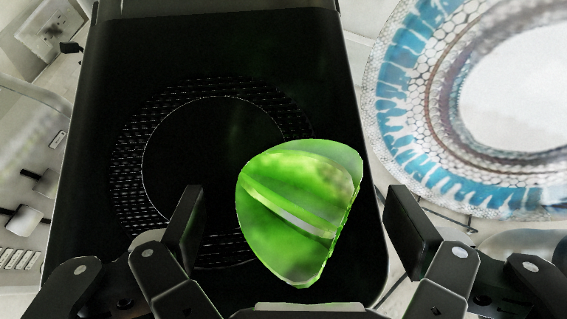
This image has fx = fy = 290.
Measured from the camera, the closer of the surface at (x=452, y=165) and the surface at (x=92, y=176) is the surface at (x=92, y=176).
The distance from the camera to the black power cord located at (x=379, y=303) is 408 mm.
Out of the wire rack located at (x=469, y=227) and the surface at (x=441, y=244), closest to the camera is the surface at (x=441, y=244).
Seen from the camera, the surface at (x=267, y=159) lies at a depth of 118 mm.
The 3D distance between the wire rack located at (x=469, y=227) and the surface at (x=92, y=176) comes to 504 mm.
From the lens, the surface at (x=126, y=190) is about 151 mm away.
In camera coordinates, the surface at (x=237, y=5) has a depth of 202 mm.
